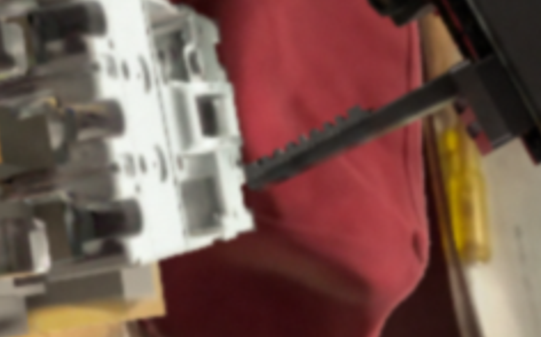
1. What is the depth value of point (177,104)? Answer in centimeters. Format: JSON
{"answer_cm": 34.5}
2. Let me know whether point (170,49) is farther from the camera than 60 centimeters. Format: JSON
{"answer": false}
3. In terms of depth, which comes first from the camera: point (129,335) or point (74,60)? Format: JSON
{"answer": "point (74,60)"}
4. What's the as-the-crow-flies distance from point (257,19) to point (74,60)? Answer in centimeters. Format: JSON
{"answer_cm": 22.2}
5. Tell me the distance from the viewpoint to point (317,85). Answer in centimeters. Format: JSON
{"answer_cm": 53.5}
